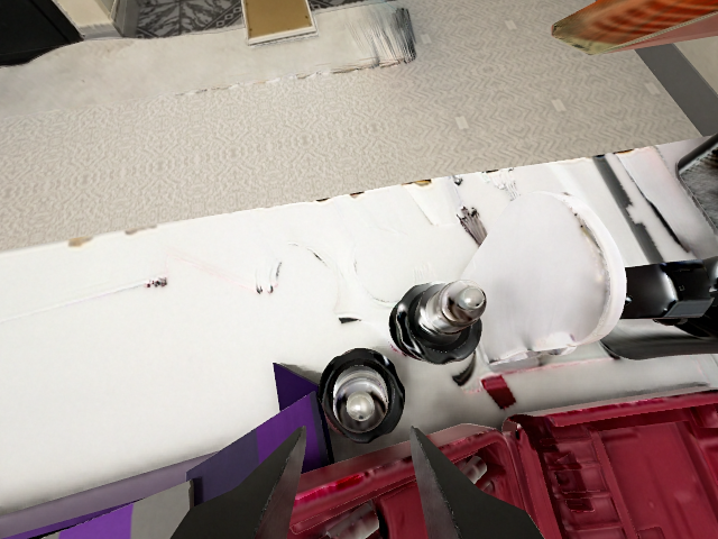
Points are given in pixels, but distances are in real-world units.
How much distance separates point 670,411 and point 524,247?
13.3cm

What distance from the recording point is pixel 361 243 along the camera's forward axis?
19.5 centimetres

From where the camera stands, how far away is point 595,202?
8.05 inches

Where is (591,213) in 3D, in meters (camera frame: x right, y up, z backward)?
(0.072, 0.017, -0.086)

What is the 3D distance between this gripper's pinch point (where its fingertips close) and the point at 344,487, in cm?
2.9

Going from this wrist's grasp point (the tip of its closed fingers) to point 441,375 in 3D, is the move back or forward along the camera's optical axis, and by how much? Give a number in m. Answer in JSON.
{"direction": "forward", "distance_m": 0.087}

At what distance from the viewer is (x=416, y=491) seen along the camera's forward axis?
0.348 ft

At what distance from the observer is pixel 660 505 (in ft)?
0.464

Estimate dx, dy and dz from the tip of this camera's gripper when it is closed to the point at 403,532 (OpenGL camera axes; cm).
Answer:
(1.6, -4.6, -1.9)

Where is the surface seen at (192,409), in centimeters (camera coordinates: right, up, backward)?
(-9.6, -8.1, -16.1)

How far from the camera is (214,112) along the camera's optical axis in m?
0.905

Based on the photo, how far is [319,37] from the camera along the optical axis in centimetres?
101.5

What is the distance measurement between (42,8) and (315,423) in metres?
1.618

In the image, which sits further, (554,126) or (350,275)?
(554,126)

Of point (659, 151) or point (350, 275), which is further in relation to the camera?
point (659, 151)

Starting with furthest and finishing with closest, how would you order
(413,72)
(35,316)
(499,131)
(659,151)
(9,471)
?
1. (413,72)
2. (499,131)
3. (659,151)
4. (35,316)
5. (9,471)

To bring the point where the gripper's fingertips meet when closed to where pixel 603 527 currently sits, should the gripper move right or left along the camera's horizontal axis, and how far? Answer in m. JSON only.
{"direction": "right", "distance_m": 0.115}

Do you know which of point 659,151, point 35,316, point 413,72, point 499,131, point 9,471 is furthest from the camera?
point 413,72

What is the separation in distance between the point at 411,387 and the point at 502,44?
4.202 feet

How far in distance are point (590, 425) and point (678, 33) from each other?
303mm

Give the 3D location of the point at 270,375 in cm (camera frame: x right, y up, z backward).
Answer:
(-5.3, -6.3, -16.7)

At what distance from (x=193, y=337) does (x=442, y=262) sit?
0.168 m

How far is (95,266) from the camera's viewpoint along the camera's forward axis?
19.0 cm

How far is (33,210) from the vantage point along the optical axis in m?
0.796

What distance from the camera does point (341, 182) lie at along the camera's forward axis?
80.7cm

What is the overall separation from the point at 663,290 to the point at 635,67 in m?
1.341

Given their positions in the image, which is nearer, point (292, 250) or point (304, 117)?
point (292, 250)
